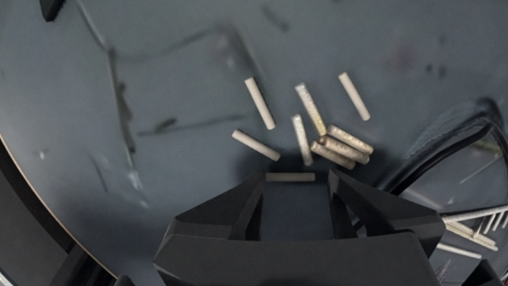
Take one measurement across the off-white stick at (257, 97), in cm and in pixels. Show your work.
True span ≈ 2.8 cm
Edge pixels: (248, 78), (272, 128)
Span in the image = √((272 − 248)² + (128 − 78)²) = 55 px
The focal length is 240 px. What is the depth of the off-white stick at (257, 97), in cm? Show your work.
Distance = focal length × true span / span in the image = 240 × 2.8 / 55 = 12.2 cm
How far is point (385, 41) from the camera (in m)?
0.108
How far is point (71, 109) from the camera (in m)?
0.123
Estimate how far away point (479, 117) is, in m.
0.125
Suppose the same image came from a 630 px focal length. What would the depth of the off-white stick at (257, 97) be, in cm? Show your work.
Distance = focal length × true span / span in the image = 630 × 2.8 / 55 = 32.1 cm
